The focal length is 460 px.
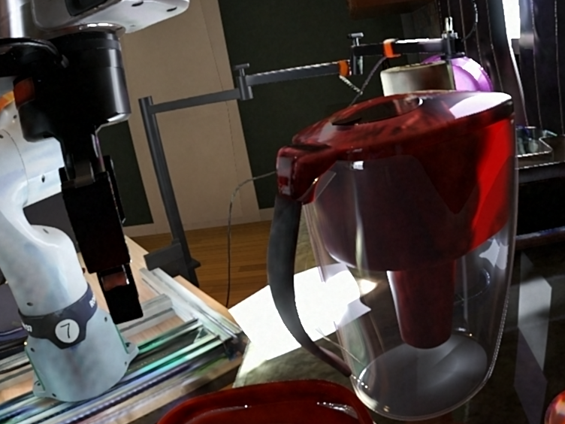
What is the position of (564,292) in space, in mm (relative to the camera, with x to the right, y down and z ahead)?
(349, 105, 489)

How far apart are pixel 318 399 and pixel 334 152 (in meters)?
0.175

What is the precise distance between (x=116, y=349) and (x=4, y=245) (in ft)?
0.770

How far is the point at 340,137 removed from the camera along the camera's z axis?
0.990 feet

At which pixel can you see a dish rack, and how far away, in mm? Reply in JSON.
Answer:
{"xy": [542, 203], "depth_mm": 556}

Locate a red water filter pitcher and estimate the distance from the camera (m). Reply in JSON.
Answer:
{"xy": [444, 303], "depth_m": 0.313}

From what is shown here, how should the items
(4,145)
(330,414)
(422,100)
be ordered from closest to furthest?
(330,414) < (422,100) < (4,145)

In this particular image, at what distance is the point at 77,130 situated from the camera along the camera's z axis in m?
0.241

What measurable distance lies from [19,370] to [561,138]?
1028mm

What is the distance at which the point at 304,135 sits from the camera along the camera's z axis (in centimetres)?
33.4

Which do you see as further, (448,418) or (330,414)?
(448,418)

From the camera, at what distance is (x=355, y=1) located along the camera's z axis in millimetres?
1822

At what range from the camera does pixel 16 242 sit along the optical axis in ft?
1.670

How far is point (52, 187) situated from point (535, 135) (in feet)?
2.853

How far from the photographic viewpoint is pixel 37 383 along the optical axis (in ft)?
2.027

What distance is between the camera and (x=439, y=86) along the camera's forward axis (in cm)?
46.7

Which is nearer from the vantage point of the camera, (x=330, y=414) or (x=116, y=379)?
(x=330, y=414)

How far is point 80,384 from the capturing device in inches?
22.98

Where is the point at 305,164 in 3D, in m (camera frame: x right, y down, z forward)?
(0.014, -0.030, 0.286)
